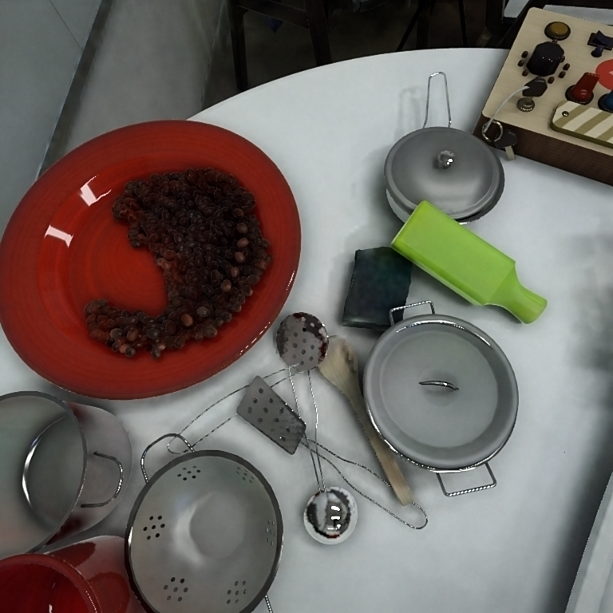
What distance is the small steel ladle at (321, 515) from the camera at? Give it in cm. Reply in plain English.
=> Close to 24.5 cm.
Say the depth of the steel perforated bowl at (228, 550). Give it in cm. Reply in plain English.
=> About 25.7 cm.
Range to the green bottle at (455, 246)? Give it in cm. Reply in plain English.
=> Roughly 28.4 cm from the viewpoint.
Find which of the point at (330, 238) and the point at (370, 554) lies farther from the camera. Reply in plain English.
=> It's the point at (330, 238).
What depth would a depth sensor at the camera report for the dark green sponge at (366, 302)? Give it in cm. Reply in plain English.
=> Roughly 29.8 cm from the viewpoint.
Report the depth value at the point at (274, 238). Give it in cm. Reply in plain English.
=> Around 32.1 cm.
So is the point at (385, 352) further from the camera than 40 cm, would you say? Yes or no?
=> no
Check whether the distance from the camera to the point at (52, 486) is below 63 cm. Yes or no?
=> yes
